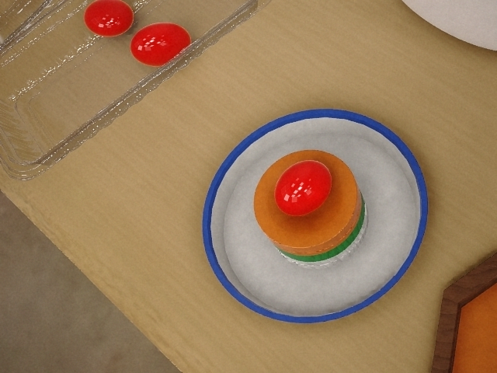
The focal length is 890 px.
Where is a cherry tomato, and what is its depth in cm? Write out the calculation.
Pixel: (300, 178)
Opposite edges: (281, 209), (325, 165)
Span in the image = √((325 − 281)² + (209 − 165)²) = 62 px
Real span ≈ 3.2 cm
Distance = focal length × real span ÷ span in the image = 890 × 3.2 ÷ 62 = 45.9 cm
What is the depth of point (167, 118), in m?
0.560
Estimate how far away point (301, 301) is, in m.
0.481
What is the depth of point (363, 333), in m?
0.468
